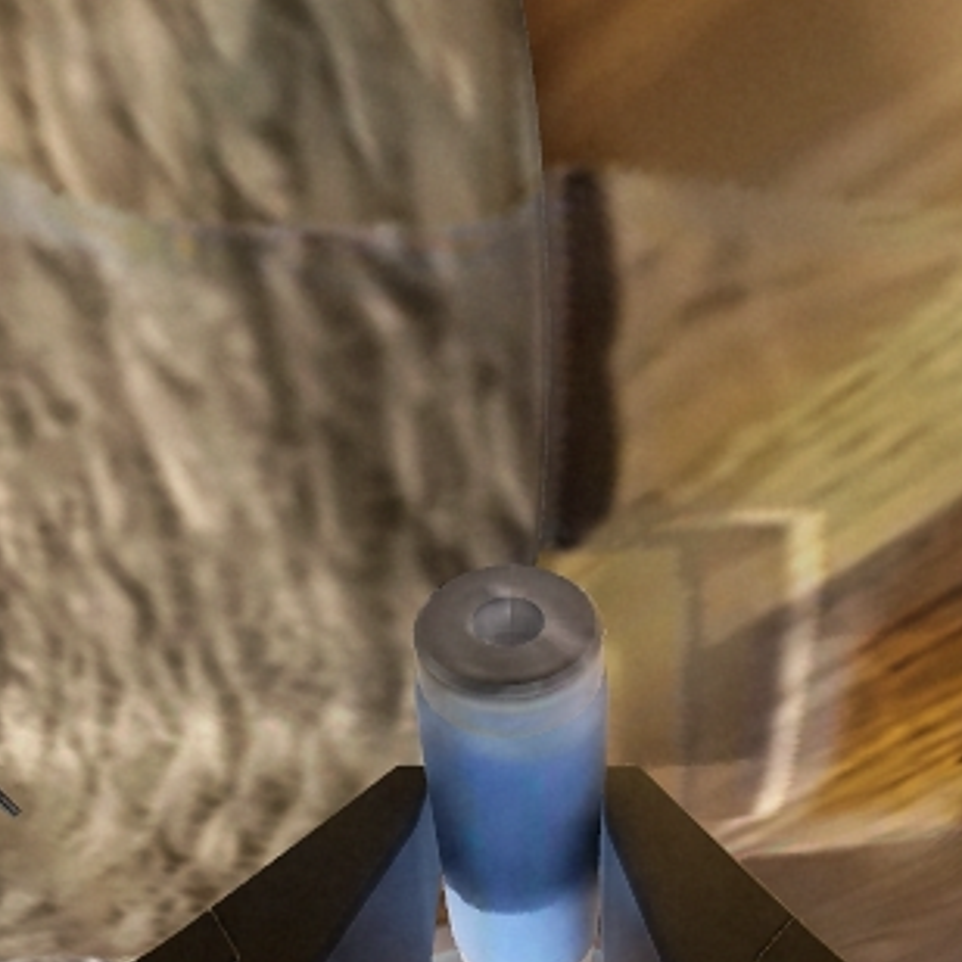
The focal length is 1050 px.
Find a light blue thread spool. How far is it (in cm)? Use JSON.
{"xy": [493, 782], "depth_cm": 8.4}
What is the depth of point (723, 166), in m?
0.089
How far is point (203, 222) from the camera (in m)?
0.086
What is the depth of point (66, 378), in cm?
9.5
